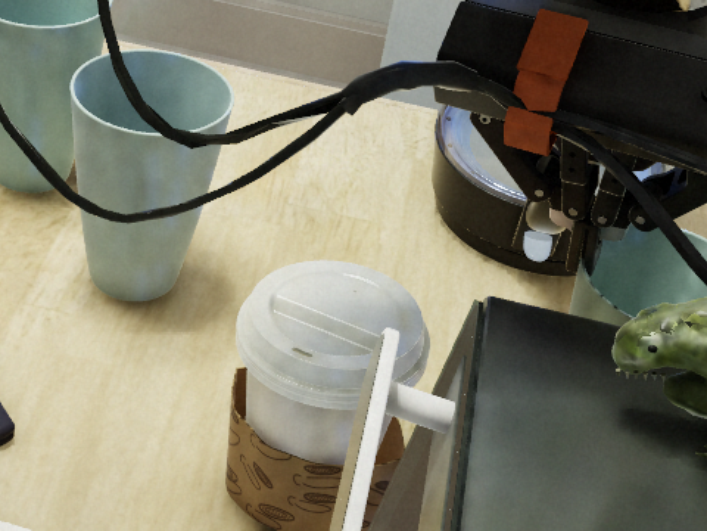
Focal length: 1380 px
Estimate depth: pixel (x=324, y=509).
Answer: 26.2 inches
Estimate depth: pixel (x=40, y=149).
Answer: 33.1 inches
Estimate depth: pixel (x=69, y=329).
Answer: 30.5 inches
